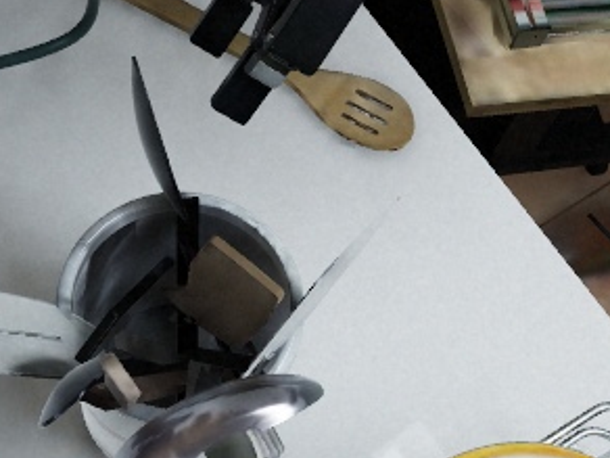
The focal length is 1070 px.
the cooking utensil at <212, 356> ↔ the black utensil at <155, 275> distance: 75 mm.
farther of the wooden spoon at <329, 95> and the cooking utensil at <212, 356>: The wooden spoon.
camera range to the black utensil at <155, 275>: 614 mm.
viewer distance to the spot at pixel <525, 99>: 1182 mm.
